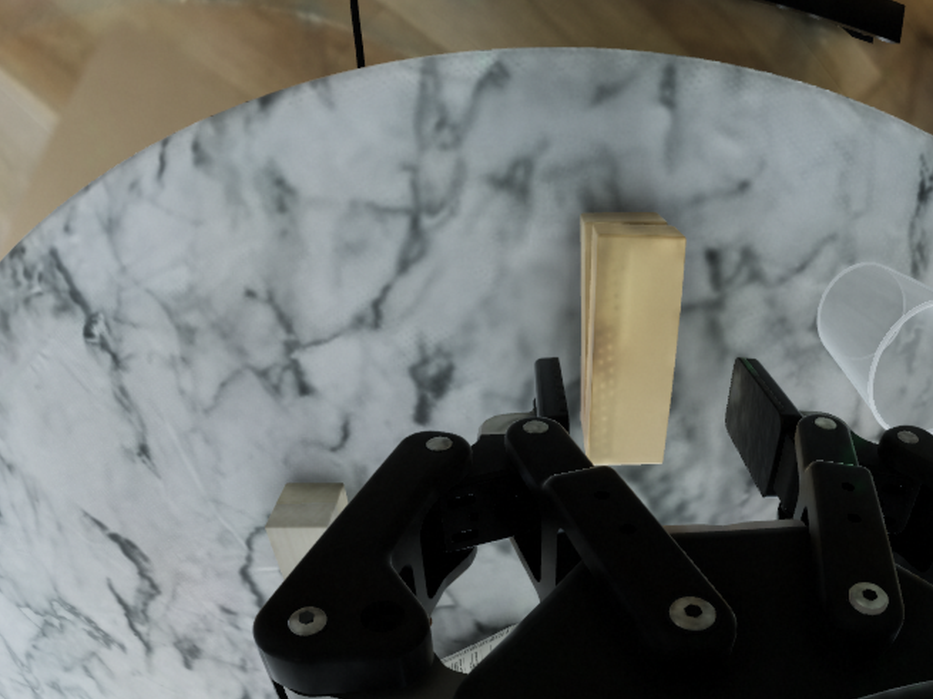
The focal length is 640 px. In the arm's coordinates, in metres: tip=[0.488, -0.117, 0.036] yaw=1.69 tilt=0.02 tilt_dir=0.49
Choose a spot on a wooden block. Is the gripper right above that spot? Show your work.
Wooden block: pixel (640, 265)
Where the gripper would land: (636, 360)
Offset right in the picture: about -0.001 m
Offset up in the picture: about 0.029 m
Picture right, in the arm's axes = (cos(yaw), sin(yaw)) = (cos(1.69), sin(1.69)) = (-0.119, 0.993)
Picture up, in the arm's axes = (-sin(yaw), cos(yaw)) = (-0.993, -0.119)
Move = offset right * picture right + offset up * picture up = -0.001 * (-0.119, 0.993) + 0.029 * (-0.993, -0.119) = (-0.029, -0.004) m
New position = tip + move = (0.488, -0.117) + (-0.029, -0.004) = (0.459, -0.121) m
Length of the move = sqrt((-0.029)^2 + (-0.004)^2) = 0.029 m
Lined up (within 0.02 m)? 0.029 >= 0.02, so no
